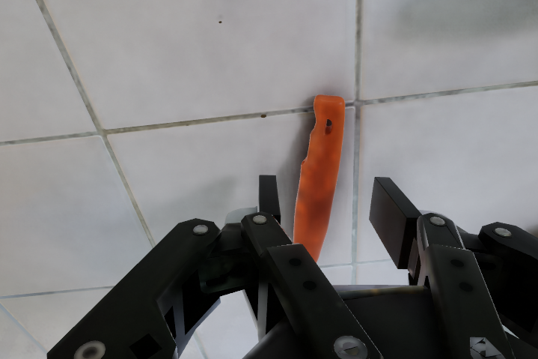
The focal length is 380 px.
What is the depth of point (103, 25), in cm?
14.0
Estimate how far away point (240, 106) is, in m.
0.162
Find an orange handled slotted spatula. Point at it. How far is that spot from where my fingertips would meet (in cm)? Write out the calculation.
Where the fingertips would meet: at (324, 194), depth ~ 17.3 cm
Orange handled slotted spatula: at (315, 211), depth ~ 18.1 cm
Ahead = object depth - fingertip depth = 18.1 - 17.3 = 0.8 cm
Right of the fingertips ~ -0.3 cm
Down from the fingertips ~ 0.9 cm
Total distance = sqrt(ahead**2 + right**2 + down**2) = sqrt(0.8**2 + (-0.3)**2 + 0.9**2) = 1.2 cm
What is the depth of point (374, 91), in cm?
16.0
